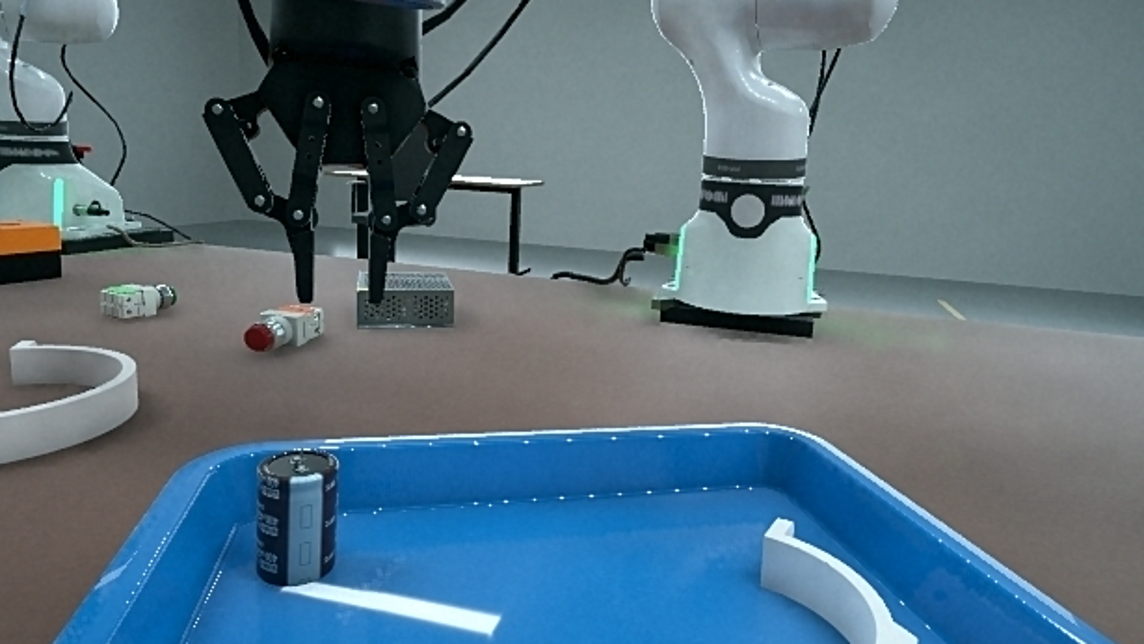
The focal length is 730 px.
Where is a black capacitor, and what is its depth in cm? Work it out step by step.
Pixel: (287, 484)
Opposite edges: (295, 586), (298, 450)
Apparent span = sqrt((298 - 295)^2 + (586 - 450)^2) = 136 px
Real span: about 5.4 cm
Depth = focal length * real span / apparent span = 730 * 5.4 / 136 = 29.0 cm
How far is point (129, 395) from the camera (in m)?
0.469
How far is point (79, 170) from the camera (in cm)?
110.3
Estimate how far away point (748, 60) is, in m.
0.769
